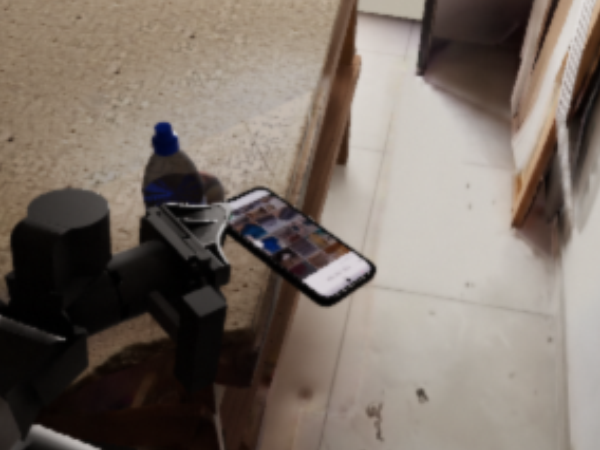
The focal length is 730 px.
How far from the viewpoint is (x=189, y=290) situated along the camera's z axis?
64.0cm

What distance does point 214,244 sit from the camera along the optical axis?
66.2cm

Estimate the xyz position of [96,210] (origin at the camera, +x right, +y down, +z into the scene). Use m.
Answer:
(-0.151, -0.012, 0.563)

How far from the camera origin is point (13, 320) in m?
0.584

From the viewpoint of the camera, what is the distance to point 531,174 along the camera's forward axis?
2156 mm

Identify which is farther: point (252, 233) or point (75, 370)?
point (252, 233)

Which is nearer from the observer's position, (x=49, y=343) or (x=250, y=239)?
(x=49, y=343)

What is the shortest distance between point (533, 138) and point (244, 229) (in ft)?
5.774

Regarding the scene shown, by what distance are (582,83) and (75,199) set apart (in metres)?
1.641

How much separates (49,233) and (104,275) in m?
0.081

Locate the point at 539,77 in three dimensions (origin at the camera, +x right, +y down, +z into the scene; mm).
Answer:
(781, -482, 2302)

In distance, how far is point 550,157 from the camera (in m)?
2.074

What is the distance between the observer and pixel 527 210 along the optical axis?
7.376 feet

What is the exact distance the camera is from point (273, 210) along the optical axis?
0.748 meters

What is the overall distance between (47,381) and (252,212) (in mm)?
268

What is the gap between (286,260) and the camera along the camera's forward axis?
2.264 feet

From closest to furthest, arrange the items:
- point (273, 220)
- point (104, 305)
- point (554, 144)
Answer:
1. point (104, 305)
2. point (273, 220)
3. point (554, 144)
